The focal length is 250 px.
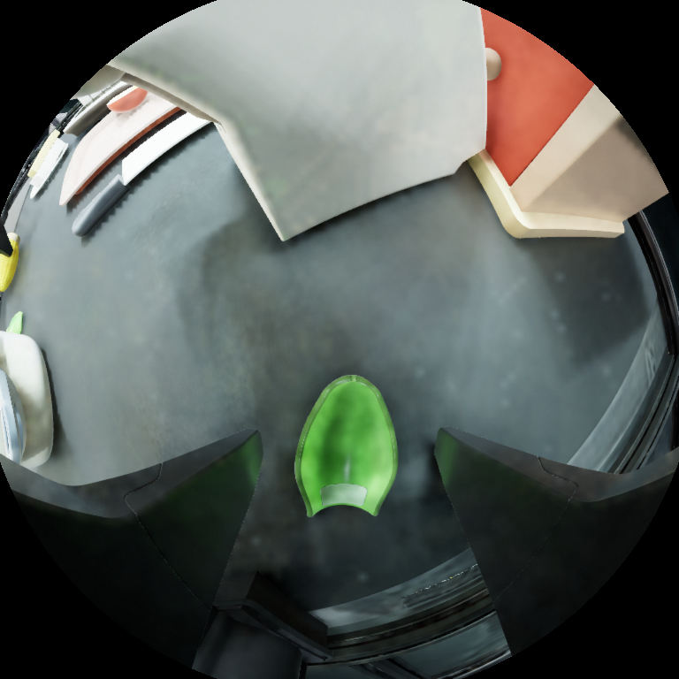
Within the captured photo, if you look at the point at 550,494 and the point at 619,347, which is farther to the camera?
the point at 619,347

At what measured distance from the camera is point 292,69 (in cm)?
2.6

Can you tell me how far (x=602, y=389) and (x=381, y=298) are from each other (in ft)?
0.48

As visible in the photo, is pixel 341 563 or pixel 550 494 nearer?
pixel 550 494

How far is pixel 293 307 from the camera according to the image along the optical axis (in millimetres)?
92

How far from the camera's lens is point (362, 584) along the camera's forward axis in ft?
0.26

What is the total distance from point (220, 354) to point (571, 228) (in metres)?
0.19

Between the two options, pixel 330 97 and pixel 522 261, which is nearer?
pixel 330 97

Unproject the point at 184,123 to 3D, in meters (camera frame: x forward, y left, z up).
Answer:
(0.101, 0.107, 0.150)

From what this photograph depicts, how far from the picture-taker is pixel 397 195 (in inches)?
3.81

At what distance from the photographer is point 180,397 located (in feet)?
0.29

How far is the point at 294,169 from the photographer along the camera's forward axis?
2.17 inches

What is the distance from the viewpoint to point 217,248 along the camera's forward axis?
0.312 feet

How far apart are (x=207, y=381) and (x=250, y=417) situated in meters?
0.02

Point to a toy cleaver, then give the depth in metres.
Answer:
(172, 130), 0.100 metres

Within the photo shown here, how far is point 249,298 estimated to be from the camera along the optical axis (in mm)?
92

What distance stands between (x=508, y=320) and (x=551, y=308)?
0.03 meters

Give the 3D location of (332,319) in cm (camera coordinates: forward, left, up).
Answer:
(9.1, 0.2, 0.7)

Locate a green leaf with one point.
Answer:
(362, 437)
